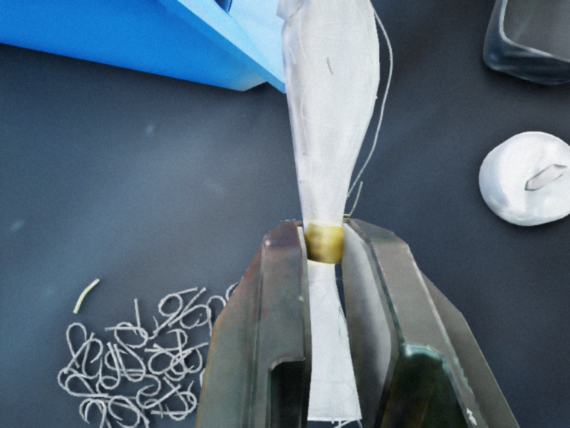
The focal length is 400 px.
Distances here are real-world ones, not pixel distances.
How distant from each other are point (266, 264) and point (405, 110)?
0.429 ft

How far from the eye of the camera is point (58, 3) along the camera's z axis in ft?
0.46

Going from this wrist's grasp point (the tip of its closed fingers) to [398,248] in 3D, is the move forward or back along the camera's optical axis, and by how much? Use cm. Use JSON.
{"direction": "back", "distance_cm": 3.3}

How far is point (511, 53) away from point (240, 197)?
0.403 feet

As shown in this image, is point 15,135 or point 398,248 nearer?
point 398,248

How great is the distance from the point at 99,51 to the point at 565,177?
19.5 centimetres

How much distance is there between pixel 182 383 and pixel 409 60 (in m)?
0.17

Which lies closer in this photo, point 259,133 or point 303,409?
point 303,409

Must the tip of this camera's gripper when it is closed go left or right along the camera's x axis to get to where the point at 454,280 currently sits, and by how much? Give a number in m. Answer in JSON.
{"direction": "right", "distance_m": 0.058}

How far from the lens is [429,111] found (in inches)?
6.97

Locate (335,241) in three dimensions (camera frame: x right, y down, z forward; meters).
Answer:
(0.013, 0.007, 0.100)

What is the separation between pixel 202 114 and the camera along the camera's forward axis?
0.579 ft

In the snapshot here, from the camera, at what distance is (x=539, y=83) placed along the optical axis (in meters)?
0.18

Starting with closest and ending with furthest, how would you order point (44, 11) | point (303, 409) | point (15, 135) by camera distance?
point (303, 409), point (44, 11), point (15, 135)

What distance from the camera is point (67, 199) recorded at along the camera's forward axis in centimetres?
17.0

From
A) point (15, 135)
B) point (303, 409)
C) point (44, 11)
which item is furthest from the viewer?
point (15, 135)

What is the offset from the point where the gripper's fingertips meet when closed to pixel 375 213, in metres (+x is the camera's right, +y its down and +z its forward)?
(0.027, -0.004, 0.060)

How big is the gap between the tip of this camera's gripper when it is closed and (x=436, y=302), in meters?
0.04

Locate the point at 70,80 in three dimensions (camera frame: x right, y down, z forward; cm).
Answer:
(-9.5, -5.9, 17.9)

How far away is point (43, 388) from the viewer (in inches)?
6.15

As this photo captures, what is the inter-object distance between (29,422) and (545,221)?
8.34 inches

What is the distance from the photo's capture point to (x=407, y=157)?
0.568 feet

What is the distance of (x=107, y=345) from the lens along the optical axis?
0.16m

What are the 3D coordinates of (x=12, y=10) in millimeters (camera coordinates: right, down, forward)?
(-103, -77, 153)

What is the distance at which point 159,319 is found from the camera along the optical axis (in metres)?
0.16

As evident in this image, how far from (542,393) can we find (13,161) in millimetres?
234
